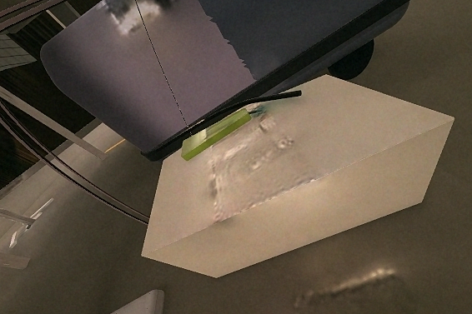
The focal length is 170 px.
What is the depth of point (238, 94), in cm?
36.7
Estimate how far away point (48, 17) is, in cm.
97.9
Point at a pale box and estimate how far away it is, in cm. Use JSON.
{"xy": [263, 176], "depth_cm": 19.7}
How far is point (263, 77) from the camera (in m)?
0.366
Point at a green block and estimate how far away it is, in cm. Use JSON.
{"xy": [200, 145], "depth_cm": 29.5}
